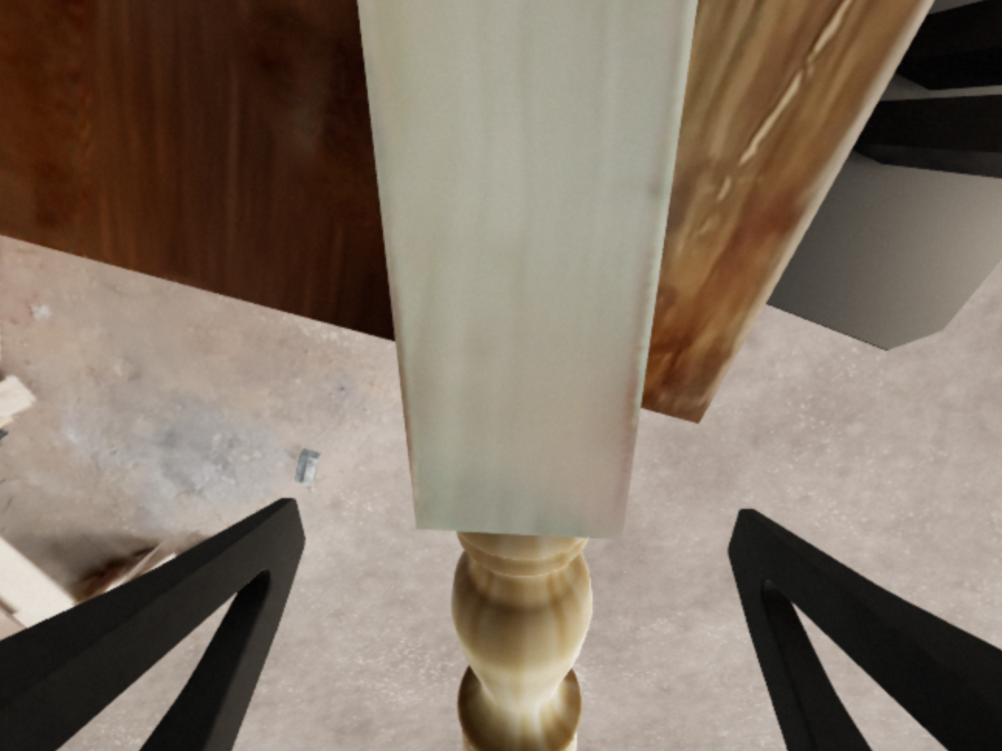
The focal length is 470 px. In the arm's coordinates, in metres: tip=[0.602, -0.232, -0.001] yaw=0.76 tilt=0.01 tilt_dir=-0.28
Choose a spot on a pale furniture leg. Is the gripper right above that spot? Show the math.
Pale furniture leg: pixel (486, 19)
Going straight down, the gripper lands at: (519, 444)
Gap right in the image ≈ -0.008 m
Gap up in the image ≈ 0.100 m
Image right, in the arm's axes = (cos(yaw), sin(yaw)) = (cos(0.76), sin(0.76)) = (0.725, 0.689)
Image up, in the arm's axes = (-sin(yaw), cos(yaw)) = (-0.689, 0.725)
Move = gap right · image right + gap up · image up = -0.008 · (0.725, 0.689) + 0.100 · (-0.689, 0.725) = (-0.075, 0.067) m
New position = tip + move = (0.602, -0.232) + (-0.075, 0.067) = (0.527, -0.165) m
Length of the move = √((-0.075)² + 0.067²) = 0.101 m
Lined up (within 0.02 m)? 0.101 ≥ 0.02, so no
